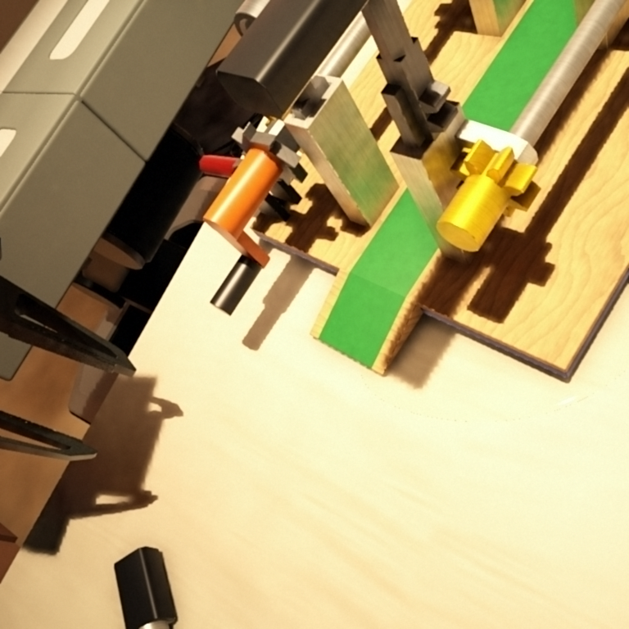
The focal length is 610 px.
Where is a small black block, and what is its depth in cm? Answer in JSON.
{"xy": [151, 611], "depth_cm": 25.5}
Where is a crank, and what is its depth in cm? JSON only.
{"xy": [232, 223], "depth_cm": 26.0}
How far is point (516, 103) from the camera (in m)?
0.292
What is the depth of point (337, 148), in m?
0.257
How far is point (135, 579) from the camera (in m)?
0.265
